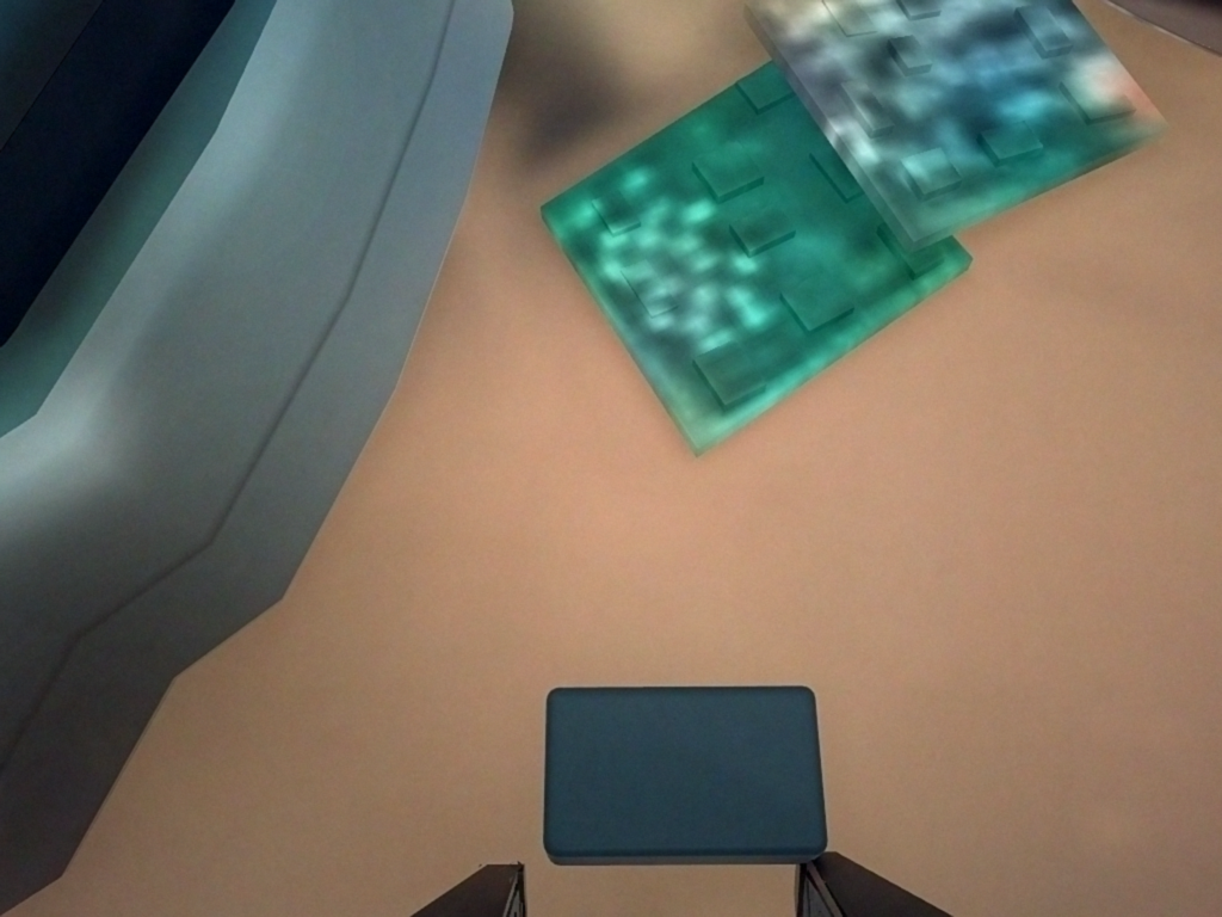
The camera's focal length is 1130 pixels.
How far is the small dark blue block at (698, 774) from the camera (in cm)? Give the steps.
Real span ≈ 2.0 cm
Endpoints: (544, 776), (822, 774)
Apparent span = √((822 − 544)² + (776 − 774)²) = 278 px
Depth = focal length × real span ÷ apparent span = 1130 × 2.0 ÷ 278 = 8.1 cm
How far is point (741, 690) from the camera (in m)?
0.083
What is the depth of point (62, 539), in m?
0.086
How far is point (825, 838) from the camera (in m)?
0.079
